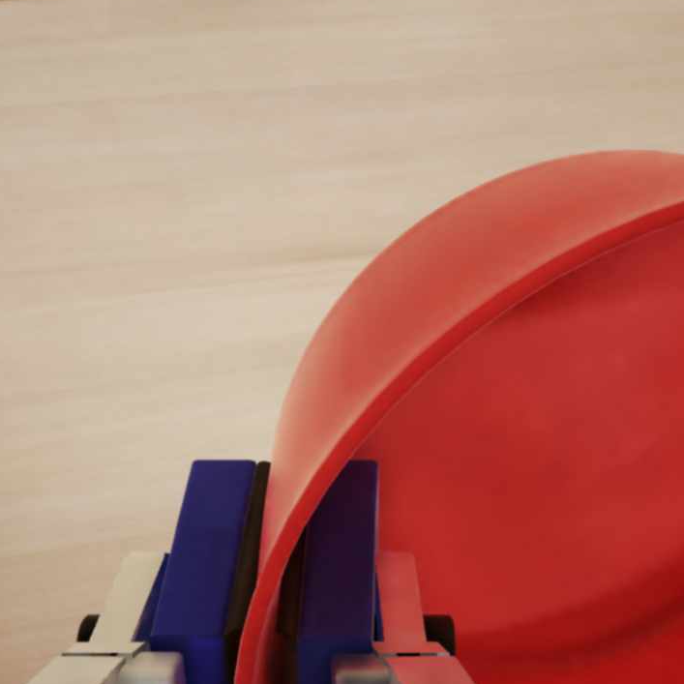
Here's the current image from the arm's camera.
The difference in camera distance, the spot at [601, 148] minus the spot at [203, 14], is five centimetres.
Between the spot at [247, 670] and the spot at [208, 35], the one that lies farther from the camera is the spot at [208, 35].
Between the spot at [521, 387] and the spot at [441, 157], the one more in the foreground is the spot at [521, 387].
